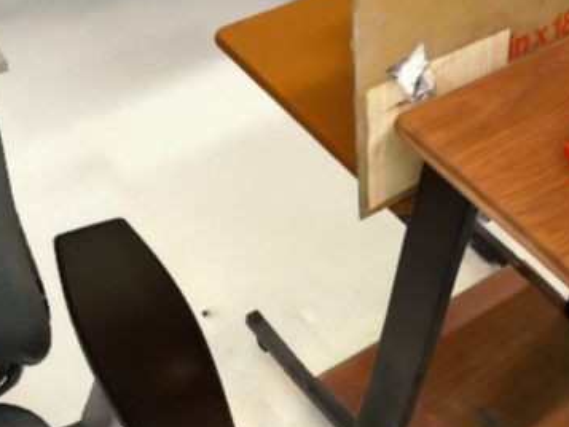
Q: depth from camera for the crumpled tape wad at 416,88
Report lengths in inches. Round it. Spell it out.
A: Forty-one inches
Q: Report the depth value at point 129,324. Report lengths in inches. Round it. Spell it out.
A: Twenty-nine inches
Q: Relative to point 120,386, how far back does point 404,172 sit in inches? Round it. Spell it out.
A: Sixteen inches
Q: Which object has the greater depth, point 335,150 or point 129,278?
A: Point 335,150
